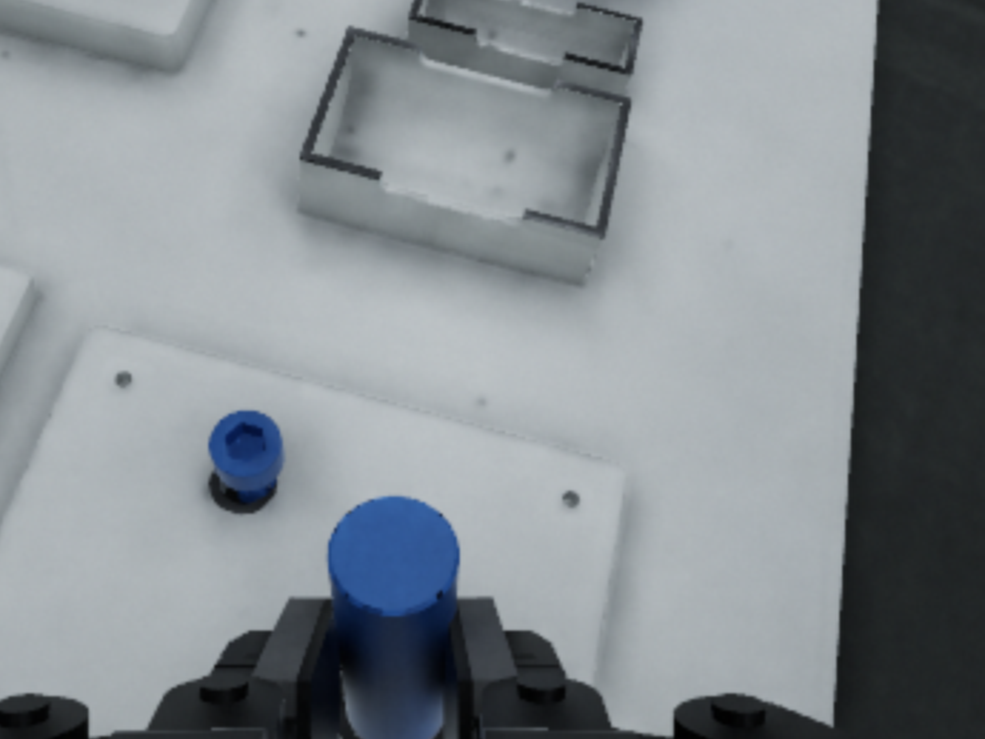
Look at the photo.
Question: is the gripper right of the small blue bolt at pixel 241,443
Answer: yes

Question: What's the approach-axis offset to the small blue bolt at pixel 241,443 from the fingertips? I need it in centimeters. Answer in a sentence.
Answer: In the gripper's forward direction, the gap from the tips to the small blue bolt at pixel 241,443 measures 4.9 centimetres.

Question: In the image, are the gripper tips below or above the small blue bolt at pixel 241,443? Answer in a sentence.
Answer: In the image, the gripper tips are below the small blue bolt at pixel 241,443.

